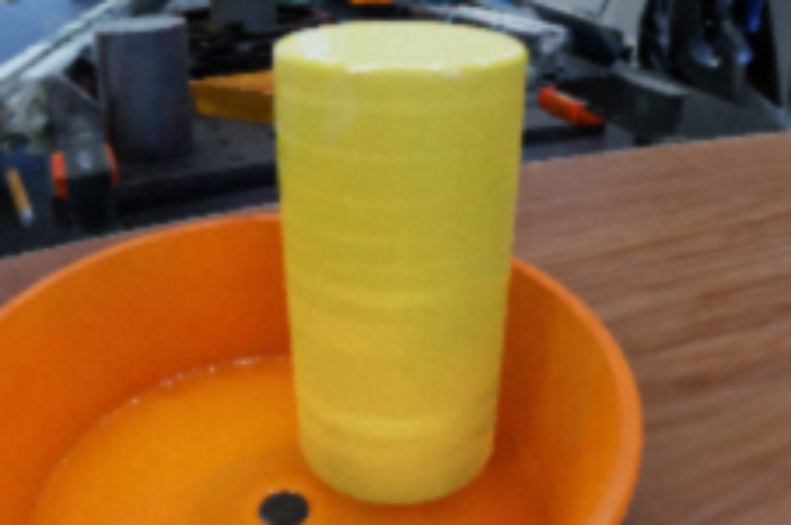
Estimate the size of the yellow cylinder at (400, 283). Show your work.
Physical span ≈ 6.3 cm
Endpoints: (400, 21), (400, 504)
Span in pixels = 504 - 21 = 483 px
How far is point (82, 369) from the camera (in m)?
0.109
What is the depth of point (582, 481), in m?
0.094
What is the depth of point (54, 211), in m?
0.286
